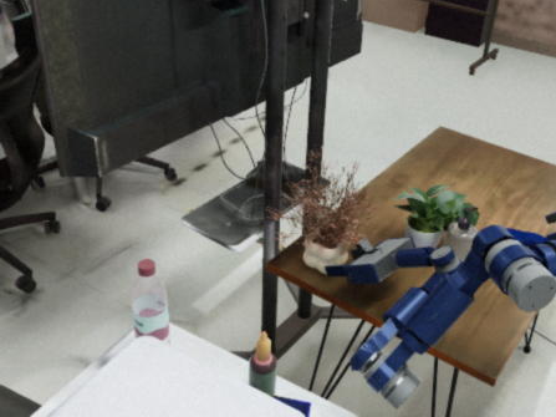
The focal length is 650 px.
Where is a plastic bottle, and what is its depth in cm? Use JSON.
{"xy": [157, 319], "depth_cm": 125.8}
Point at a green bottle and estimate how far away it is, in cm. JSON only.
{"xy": [266, 379], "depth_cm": 119.8}
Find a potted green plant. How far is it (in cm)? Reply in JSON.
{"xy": [421, 230], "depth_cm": 166.2}
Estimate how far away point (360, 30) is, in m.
2.19
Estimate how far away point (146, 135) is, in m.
1.51
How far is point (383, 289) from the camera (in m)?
1.58
